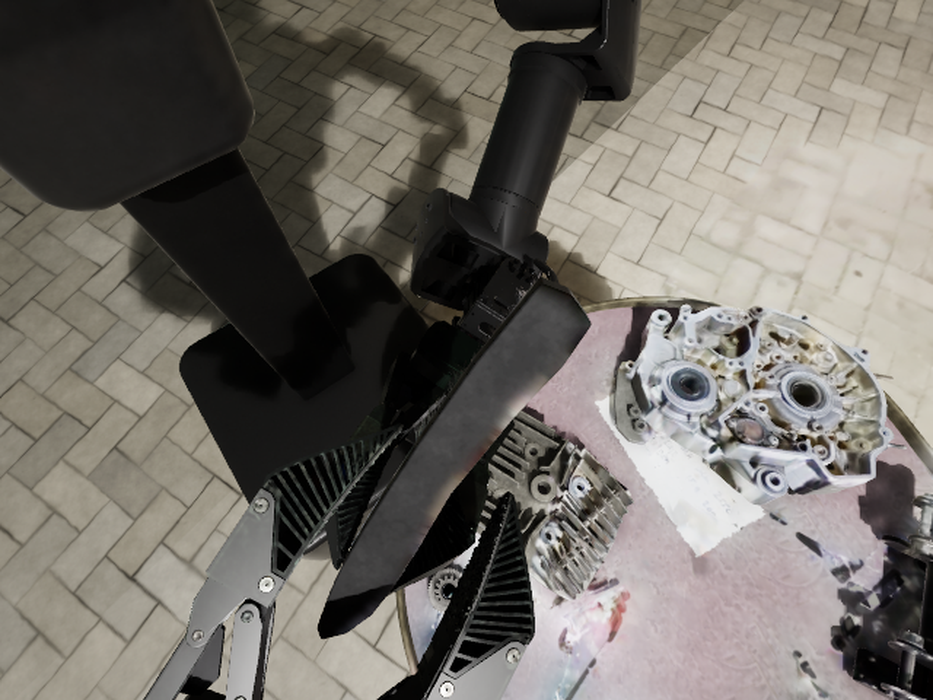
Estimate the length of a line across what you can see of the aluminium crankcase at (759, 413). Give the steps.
Real size: about 20.1 cm
Edge pixels: (726, 481), (807, 317)
Size in pixels = sqrt((807 - 726)^2 + (481 - 317)^2) = 183 px
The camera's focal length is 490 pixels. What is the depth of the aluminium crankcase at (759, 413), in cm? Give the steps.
Depth = focal length * real size / size in pixels = 490 * 20.1 / 183 = 53.8 cm
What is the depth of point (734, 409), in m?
0.482
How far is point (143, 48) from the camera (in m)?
0.305
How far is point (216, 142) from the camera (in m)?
0.385
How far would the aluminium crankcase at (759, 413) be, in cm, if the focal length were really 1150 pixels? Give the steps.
Depth = focal length * real size / size in pixels = 1150 * 20.1 / 183 = 126.3 cm
